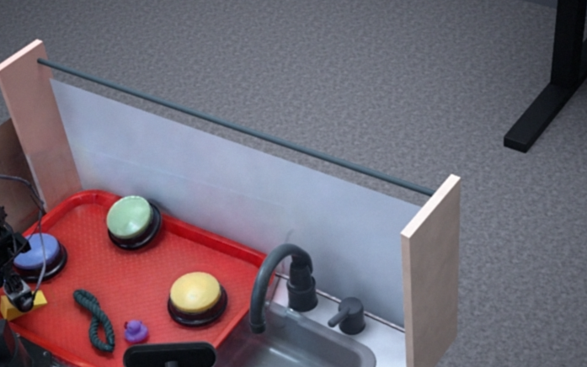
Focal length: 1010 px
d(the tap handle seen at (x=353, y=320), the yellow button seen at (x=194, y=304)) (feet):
0.7
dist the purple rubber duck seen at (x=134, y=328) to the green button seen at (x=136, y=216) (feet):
0.7
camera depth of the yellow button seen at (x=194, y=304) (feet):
4.7
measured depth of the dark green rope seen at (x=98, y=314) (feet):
4.8
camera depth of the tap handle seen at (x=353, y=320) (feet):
4.6
